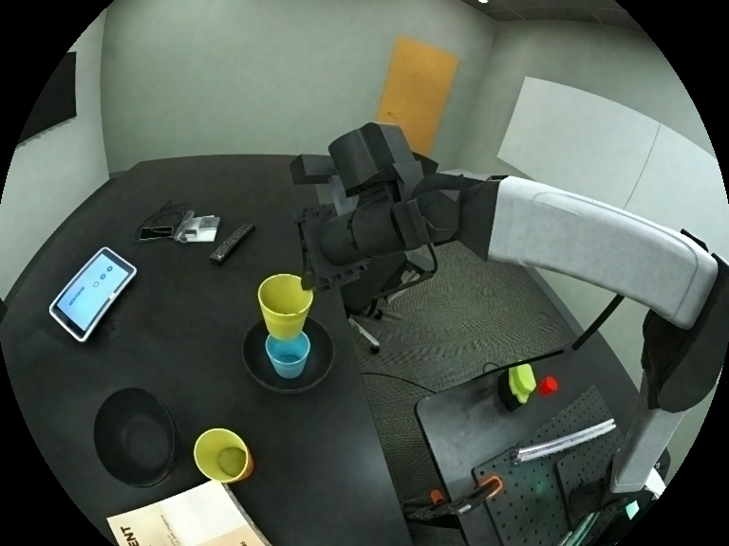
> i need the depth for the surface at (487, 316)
about 1807mm
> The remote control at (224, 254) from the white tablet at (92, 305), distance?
about 411mm
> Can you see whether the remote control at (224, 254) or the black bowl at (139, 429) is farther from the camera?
the remote control
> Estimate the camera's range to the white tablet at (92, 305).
about 365mm
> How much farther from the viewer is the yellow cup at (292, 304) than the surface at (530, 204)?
about 272mm
